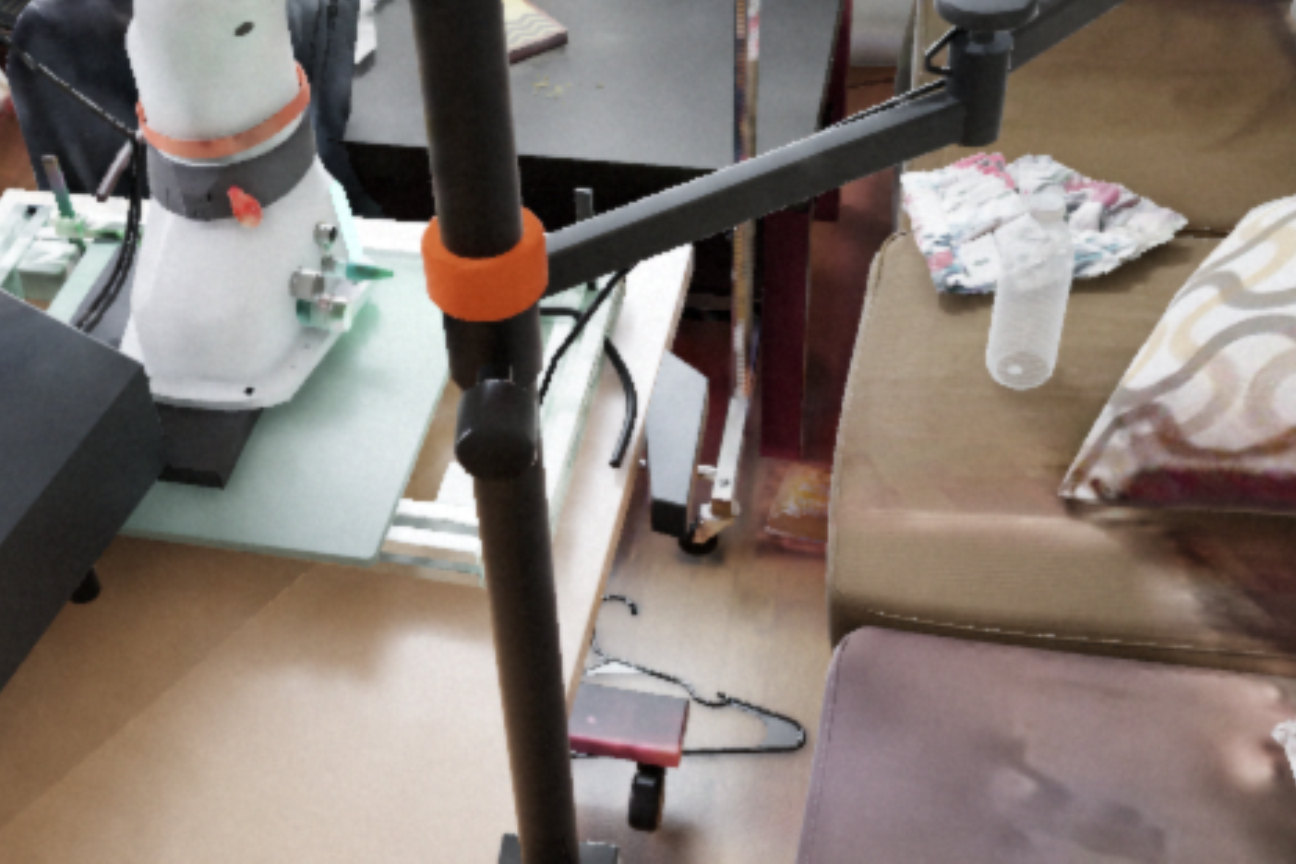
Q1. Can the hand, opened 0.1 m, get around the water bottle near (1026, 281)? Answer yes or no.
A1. yes

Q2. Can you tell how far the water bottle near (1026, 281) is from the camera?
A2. I'd estimate 1.47 m.

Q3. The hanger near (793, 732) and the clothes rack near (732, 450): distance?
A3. Roughly 0.35 m.

